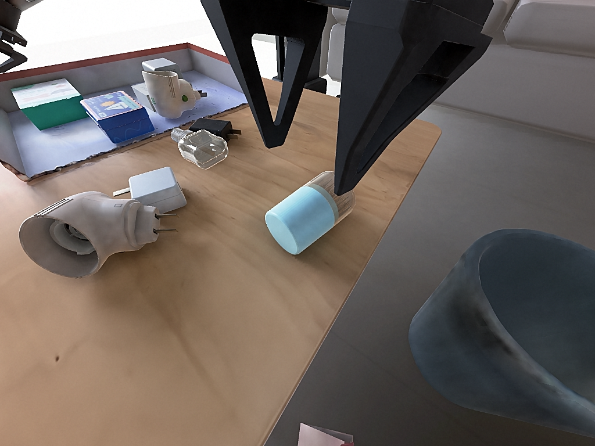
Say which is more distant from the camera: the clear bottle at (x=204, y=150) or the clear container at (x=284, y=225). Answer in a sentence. Checking the clear bottle at (x=204, y=150) against the clear container at (x=284, y=225), the farther from the camera turns out to be the clear bottle.
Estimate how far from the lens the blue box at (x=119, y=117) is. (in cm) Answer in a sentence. The camera sees the blue box at (x=119, y=117) at a depth of 26.7 centimetres.
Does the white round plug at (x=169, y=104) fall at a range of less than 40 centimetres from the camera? Yes.
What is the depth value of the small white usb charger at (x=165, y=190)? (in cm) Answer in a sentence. The camera sees the small white usb charger at (x=165, y=190) at a depth of 19.3 centimetres.
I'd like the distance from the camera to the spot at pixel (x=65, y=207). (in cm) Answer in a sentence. From the viewpoint of this photo, the spot at pixel (x=65, y=207) is 14.2 centimetres away.
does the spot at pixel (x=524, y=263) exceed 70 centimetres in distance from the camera No.
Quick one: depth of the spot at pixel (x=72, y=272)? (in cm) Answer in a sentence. Seen from the camera, the spot at pixel (x=72, y=272) lies at a depth of 15.7 centimetres.
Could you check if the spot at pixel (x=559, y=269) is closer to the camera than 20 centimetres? No.
